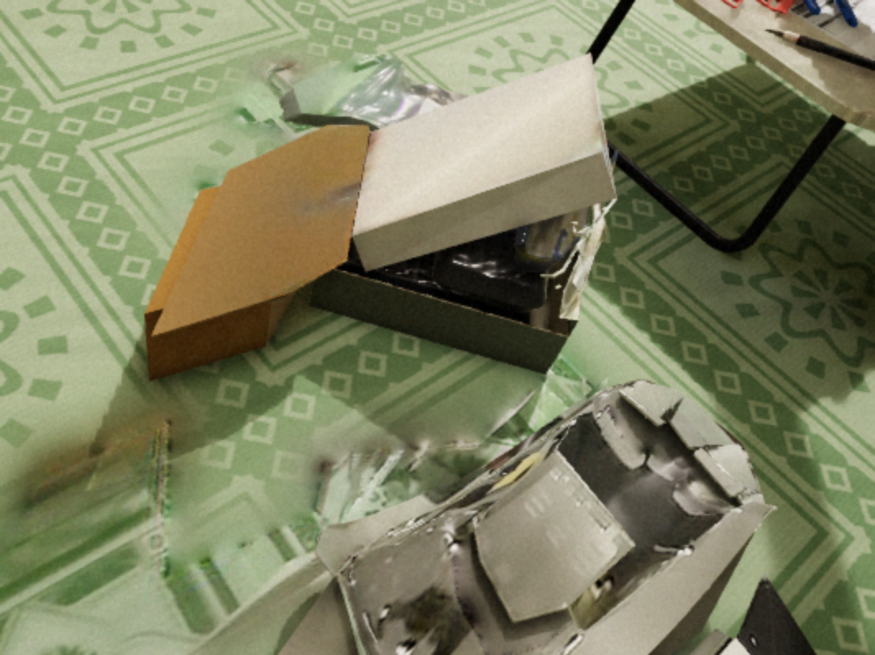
In the real world, how wide is the model kit box @ (409,183)? Report lengths in cm.

Roughly 21.6 cm

Depth to the model kit box @ (409,183), please. Report lengths in cm.

Roughly 69.7 cm

Find the distance between the black hobby knife @ (824,48) and the model kit box @ (409,183). Report lengths in cm.

Roughly 41.7 cm

Looking at this photo, what's the depth of the black hobby knife @ (824,48)? Report lengths in cm.

Roughly 73.8 cm

